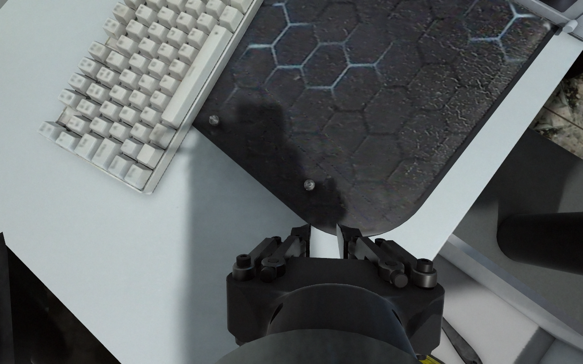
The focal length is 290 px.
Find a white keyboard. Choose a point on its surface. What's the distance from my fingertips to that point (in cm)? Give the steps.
Where the fingertips would meet: at (323, 227), depth ≈ 24.0 cm
White keyboard: at (113, 100), depth ≈ 30.2 cm
Forward = object depth - fingertip depth = 30.2 - 24.0 = 6.2 cm
Right of the fingertips ≈ -21.3 cm
Down from the fingertips ≈ -12.3 cm
Distance = sqrt(forward^2 + right^2 + down^2) = sqrt(6.2^2 + (-21.3)^2 + (-12.3)^2) = 25.4 cm
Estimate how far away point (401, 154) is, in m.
0.289
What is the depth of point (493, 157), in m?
0.282
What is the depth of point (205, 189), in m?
0.309
